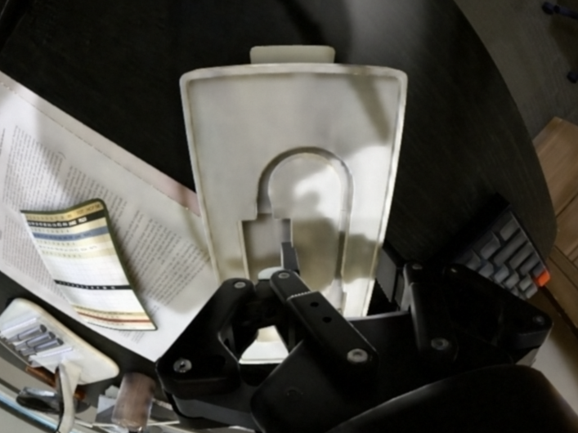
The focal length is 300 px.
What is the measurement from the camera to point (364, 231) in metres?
0.152

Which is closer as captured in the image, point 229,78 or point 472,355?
point 472,355

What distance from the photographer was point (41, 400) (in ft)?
0.986

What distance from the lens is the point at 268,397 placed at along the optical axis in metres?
0.066

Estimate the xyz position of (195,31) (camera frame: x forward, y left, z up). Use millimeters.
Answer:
(140, 53, 106)

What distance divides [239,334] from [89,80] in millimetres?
176

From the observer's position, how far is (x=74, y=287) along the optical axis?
22.4cm

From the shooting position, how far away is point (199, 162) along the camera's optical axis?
126mm

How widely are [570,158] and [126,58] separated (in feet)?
4.335

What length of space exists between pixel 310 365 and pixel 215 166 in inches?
3.58

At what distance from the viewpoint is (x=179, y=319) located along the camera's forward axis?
259 millimetres

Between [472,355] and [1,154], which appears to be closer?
[472,355]

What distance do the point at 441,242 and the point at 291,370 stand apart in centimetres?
21.5

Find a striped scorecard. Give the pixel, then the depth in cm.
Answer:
(100, 283), 21.8 cm

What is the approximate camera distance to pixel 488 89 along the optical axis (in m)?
0.167

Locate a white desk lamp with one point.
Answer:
(87, 370)

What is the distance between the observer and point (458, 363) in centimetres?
7.0

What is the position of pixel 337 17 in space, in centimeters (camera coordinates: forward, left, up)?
(14.2, -2.8, 11.5)

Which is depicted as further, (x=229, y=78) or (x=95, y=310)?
(x=95, y=310)
